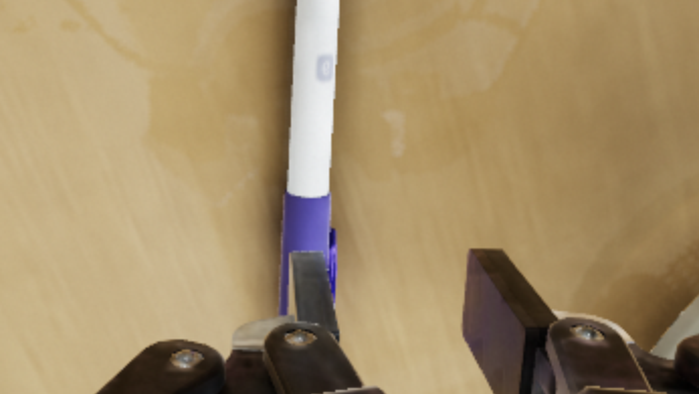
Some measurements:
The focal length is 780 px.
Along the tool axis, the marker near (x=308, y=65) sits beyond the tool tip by 4.4cm.
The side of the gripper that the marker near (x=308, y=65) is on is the left.
